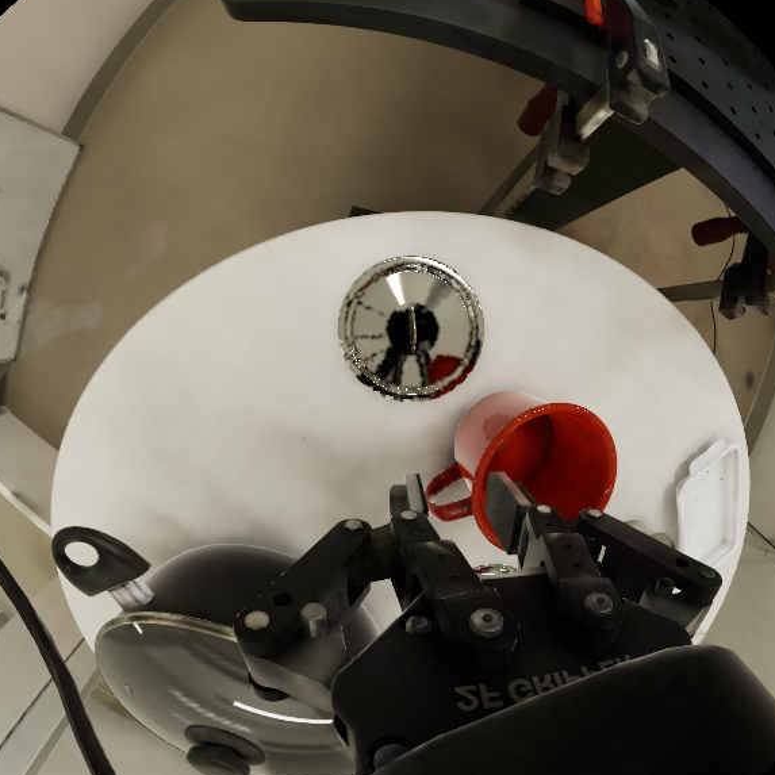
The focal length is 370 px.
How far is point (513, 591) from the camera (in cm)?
8.1
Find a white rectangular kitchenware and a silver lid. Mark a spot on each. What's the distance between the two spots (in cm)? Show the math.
White rectangular kitchenware: at (712, 525), depth ≈ 27.2 cm
Silver lid: at (429, 311), depth ≈ 23.8 cm
Difference across the image ≈ 39.7 cm
Depth difference = 27.2 − 23.8 = 3.4 cm
Straight-line distance = √(difference across the image² + depth difference²) = √(39.7² + 3.4²) = 39.8 cm
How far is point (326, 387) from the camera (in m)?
0.256
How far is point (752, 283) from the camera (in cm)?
15.5
